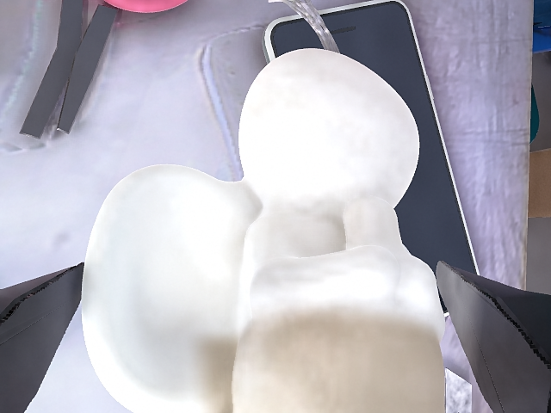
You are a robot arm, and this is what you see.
Input: Gripper needs to face the pink scissors at pixel (65, 69). What's the shift across and up/down? Measure in centimeters. Return JSON. Count right and up as positive.
Output: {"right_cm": -8.1, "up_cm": 3.7}
Input: Advance the TCP 7.7 centimeters along its approach direction: would it remain short of the pink scissors at pixel (65, 69)? Return JSON.
Output: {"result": true}
